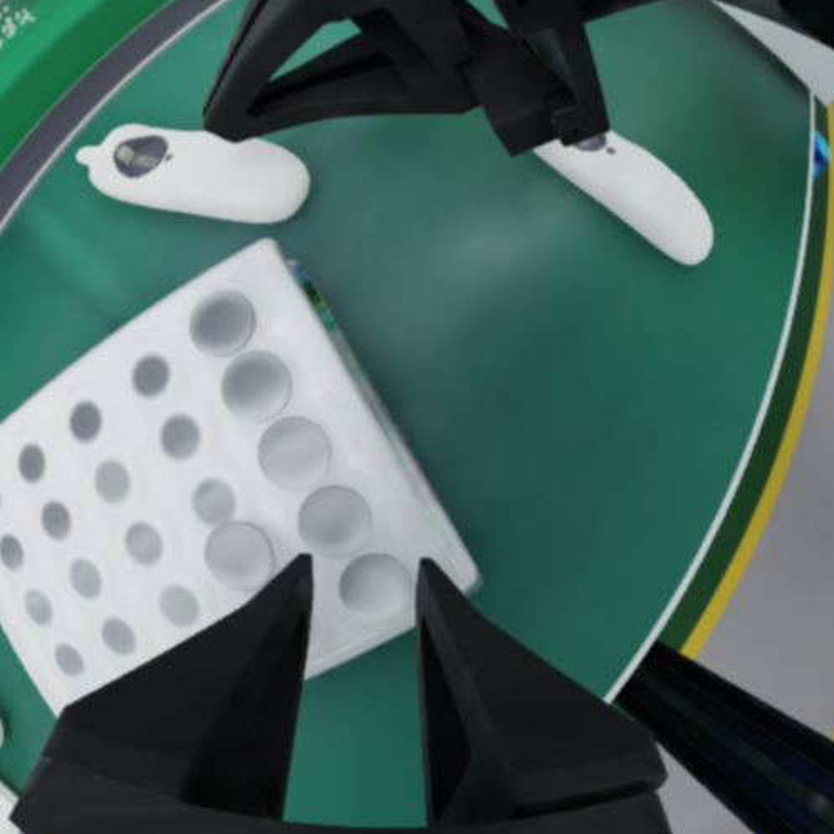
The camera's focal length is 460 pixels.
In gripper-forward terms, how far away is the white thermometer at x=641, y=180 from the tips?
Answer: 8.0 centimetres
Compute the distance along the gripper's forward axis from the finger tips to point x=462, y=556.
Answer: 1.8 centimetres
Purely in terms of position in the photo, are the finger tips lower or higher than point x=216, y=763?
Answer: higher
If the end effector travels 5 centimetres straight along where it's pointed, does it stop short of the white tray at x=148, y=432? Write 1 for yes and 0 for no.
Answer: 0
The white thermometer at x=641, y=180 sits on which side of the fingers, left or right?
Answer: right
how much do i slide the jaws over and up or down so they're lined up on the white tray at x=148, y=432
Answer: 6.4 centimetres left and 2.9 centimetres up
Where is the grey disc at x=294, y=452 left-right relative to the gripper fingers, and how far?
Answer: 1.9 centimetres left
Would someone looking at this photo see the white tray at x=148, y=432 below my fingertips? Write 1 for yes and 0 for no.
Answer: 0
